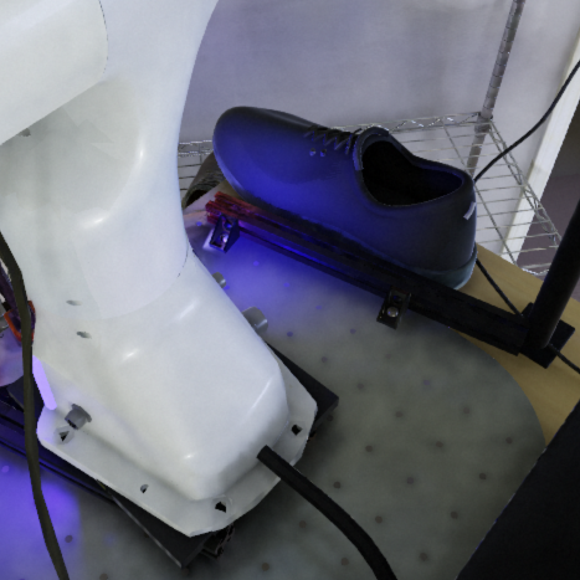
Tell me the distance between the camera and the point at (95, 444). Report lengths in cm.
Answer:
Approx. 53.3 centimeters.
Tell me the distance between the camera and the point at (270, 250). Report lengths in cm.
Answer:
Approx. 70.4 centimeters.
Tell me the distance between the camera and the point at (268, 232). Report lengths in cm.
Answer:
Approx. 68.6 centimeters.
